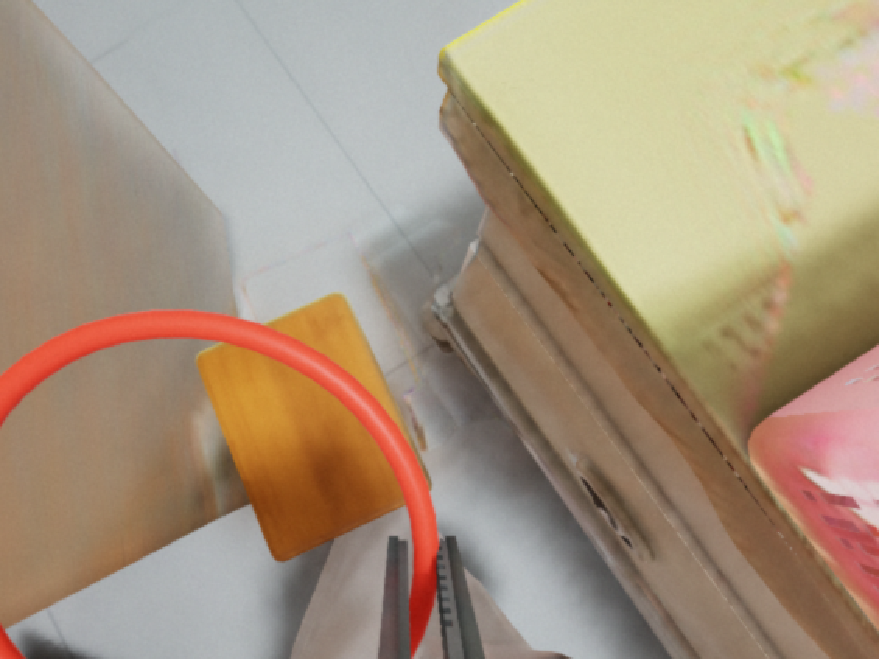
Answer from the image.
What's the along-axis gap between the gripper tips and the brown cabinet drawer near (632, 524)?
204mm
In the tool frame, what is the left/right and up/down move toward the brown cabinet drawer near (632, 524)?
Right by 216mm and down by 159mm
